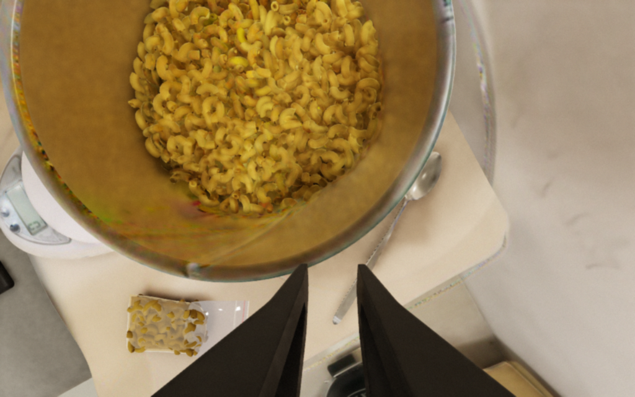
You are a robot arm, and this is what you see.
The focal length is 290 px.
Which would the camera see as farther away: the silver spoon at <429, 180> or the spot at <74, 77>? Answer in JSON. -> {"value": "silver spoon at <429, 180>"}
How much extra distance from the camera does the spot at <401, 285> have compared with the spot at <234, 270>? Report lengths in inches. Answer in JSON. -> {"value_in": 5}
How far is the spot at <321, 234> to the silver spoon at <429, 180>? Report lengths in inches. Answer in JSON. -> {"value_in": 5}
